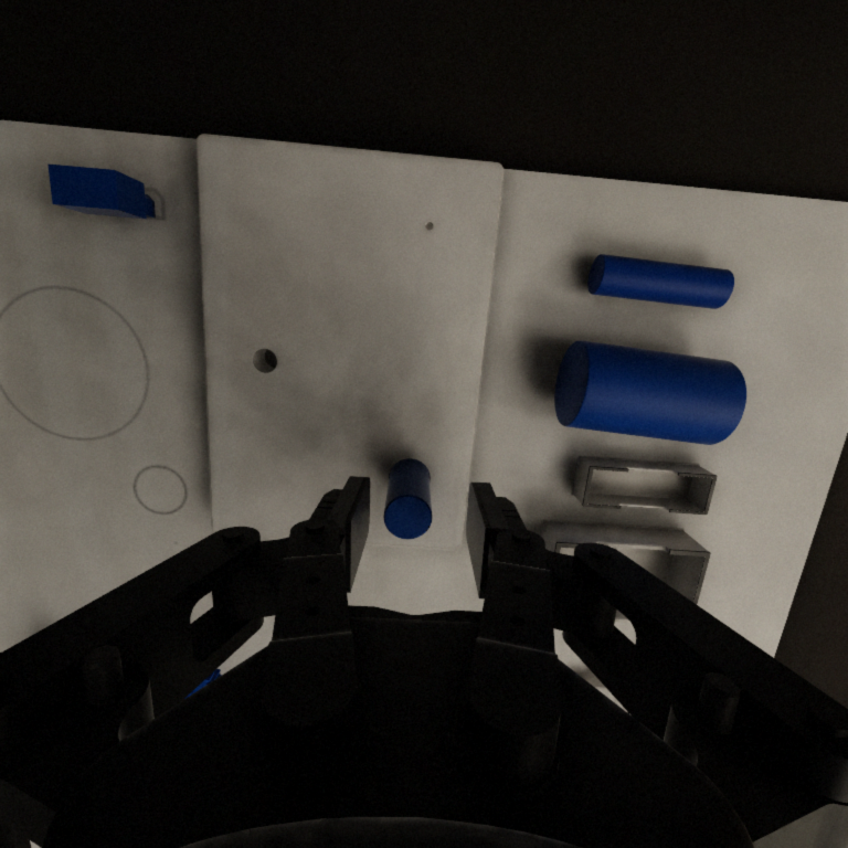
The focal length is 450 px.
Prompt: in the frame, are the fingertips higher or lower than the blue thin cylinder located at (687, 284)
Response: lower

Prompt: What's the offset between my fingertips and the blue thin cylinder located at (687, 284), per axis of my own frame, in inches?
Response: right: 3.9, then up: 3.0, then forward: 1.3

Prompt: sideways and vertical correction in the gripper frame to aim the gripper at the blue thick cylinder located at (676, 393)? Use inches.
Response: right: 3.6, then up: 1.5

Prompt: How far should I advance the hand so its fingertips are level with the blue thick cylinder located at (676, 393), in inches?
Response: 0.5

